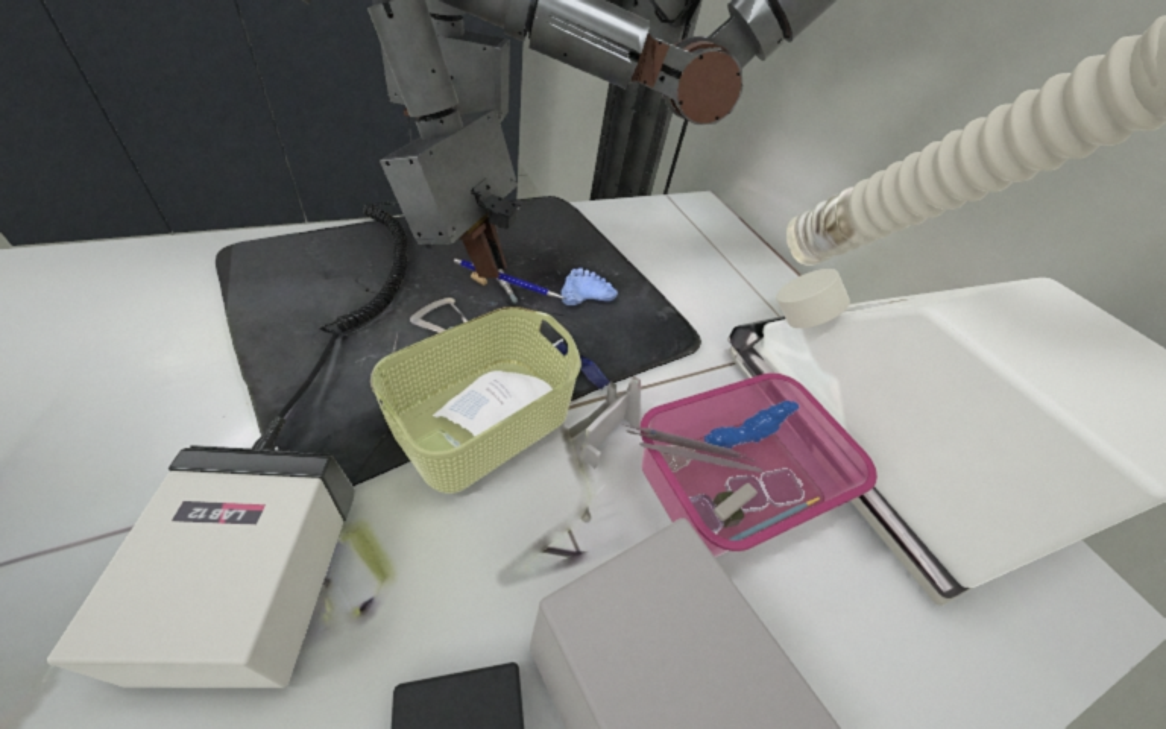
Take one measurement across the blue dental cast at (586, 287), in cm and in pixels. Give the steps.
Actual size ≈ 6.7 cm
Edge pixels: (563, 287), (611, 287)
Size in the image = 611 - 563 = 48 px
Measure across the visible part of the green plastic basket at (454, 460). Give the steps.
Actual size ≈ 18.0 cm
Edge pixels: (395, 438), (576, 347)
Size in the image = sqrt((576 - 395)^2 + (438 - 347)^2) = 203 px
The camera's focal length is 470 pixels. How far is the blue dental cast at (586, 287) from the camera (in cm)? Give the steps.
Depth = focal length * actual size / size in the image = 470 * 6.7 / 48 = 65.6 cm
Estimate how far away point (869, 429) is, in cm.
44.9
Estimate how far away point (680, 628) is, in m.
0.274
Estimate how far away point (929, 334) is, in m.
0.382
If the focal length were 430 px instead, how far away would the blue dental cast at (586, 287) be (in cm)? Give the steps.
Depth = focal length * actual size / size in the image = 430 * 6.7 / 48 = 60.0 cm
